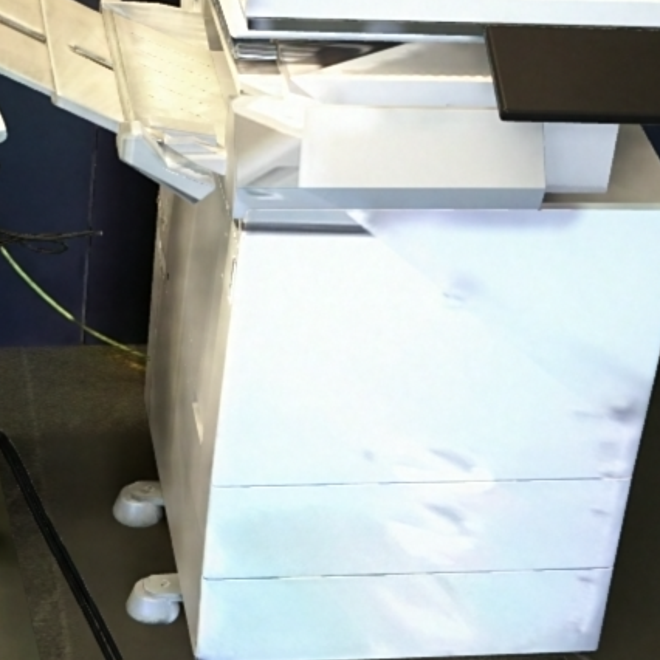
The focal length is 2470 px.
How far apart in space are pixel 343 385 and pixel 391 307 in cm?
13.2

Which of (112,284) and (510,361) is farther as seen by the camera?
(112,284)

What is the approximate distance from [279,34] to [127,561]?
38.88 inches

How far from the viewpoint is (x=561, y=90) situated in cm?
303.6

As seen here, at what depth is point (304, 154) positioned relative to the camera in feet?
10.12

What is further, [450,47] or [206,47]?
[206,47]

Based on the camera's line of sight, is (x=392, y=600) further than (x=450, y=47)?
Yes

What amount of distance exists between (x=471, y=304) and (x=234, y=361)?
0.32 m

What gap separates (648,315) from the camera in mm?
3295

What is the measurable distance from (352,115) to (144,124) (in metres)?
0.27

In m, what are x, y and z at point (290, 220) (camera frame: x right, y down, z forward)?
(-0.050, -0.138, 3.115)

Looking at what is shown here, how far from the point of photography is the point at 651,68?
308.1 cm

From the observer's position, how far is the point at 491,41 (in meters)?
3.06

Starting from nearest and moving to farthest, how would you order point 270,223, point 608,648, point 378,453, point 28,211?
point 270,223 → point 378,453 → point 608,648 → point 28,211

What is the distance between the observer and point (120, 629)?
11.894 ft

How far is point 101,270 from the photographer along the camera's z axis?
164.25 inches

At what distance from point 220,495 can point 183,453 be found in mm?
271

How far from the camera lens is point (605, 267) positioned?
3238mm

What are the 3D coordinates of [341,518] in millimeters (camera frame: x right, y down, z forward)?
(16, 259, 3398)

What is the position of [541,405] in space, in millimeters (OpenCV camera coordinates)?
(287, 102, 3349)

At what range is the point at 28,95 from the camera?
13.001ft

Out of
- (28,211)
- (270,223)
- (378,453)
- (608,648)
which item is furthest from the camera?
(28,211)

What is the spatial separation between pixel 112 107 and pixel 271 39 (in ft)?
0.74
